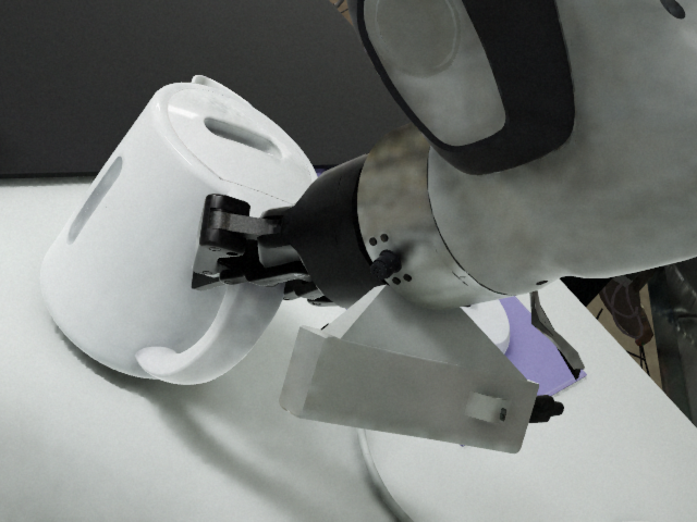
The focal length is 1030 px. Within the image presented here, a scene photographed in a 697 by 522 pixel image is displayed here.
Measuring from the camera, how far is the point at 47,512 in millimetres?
569

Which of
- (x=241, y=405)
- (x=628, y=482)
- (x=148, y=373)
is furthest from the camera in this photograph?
(x=628, y=482)

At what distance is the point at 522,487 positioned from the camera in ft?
2.775

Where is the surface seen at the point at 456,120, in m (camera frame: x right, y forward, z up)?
(0.038, 0.365, 0.050)

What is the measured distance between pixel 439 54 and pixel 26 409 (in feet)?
1.241

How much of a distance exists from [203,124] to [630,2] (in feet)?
1.100

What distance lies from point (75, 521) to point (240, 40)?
67.8 cm

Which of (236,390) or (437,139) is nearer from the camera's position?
(437,139)

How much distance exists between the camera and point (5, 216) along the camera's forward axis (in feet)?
2.375

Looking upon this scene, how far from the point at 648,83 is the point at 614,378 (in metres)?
0.788

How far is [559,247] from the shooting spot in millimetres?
385

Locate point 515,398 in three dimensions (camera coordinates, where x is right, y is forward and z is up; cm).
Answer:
(8.0, 49.2, -6.6)

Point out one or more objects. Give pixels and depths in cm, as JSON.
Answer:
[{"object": "kettle cable", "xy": [364, 445], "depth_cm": 75.0}]

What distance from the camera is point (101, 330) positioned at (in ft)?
2.106

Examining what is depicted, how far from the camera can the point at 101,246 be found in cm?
62.5

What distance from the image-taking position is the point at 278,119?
1.045 meters

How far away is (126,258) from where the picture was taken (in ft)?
2.026

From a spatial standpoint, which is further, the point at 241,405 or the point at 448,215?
the point at 241,405
